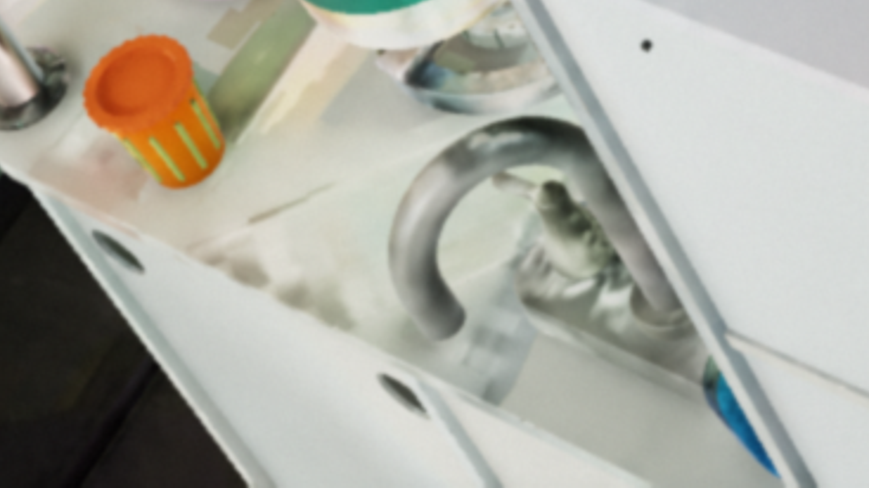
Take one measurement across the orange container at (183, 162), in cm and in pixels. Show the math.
Real size ≈ 4.0 cm
Edges: (143, 168), (215, 116)
Apparent size = √((215 - 143)² + (168 - 116)²) = 89 px
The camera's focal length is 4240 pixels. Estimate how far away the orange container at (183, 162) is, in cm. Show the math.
Distance from the camera = focal length · real size / apparent size = 4240 · 4.0 / 89 = 190.6 cm
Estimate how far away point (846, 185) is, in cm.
134.8
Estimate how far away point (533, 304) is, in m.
1.753
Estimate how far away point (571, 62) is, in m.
1.415
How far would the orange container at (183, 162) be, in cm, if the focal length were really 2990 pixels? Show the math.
Distance from the camera = focal length · real size / apparent size = 2990 · 4.0 / 89 = 134.4 cm
